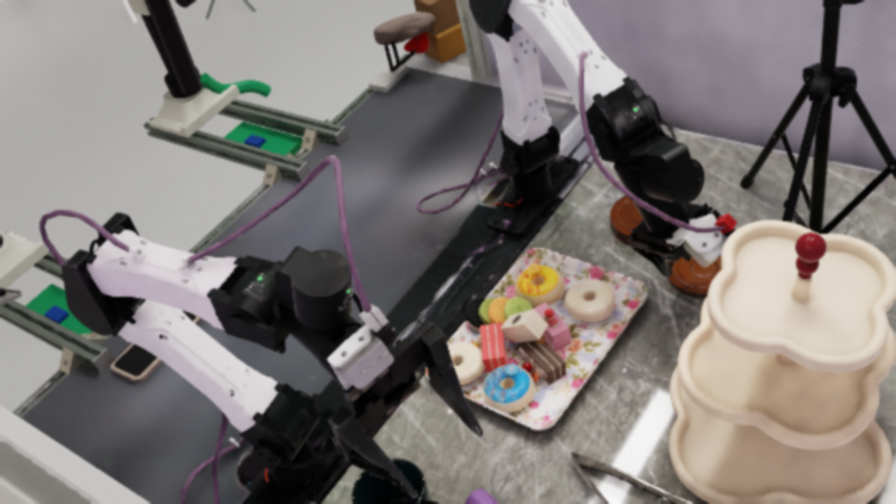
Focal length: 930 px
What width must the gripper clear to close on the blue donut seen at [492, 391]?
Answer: Looks like 0.07 metres.
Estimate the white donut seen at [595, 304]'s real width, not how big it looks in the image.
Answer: Roughly 0.07 metres.
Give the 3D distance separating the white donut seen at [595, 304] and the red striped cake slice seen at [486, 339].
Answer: About 0.16 metres.
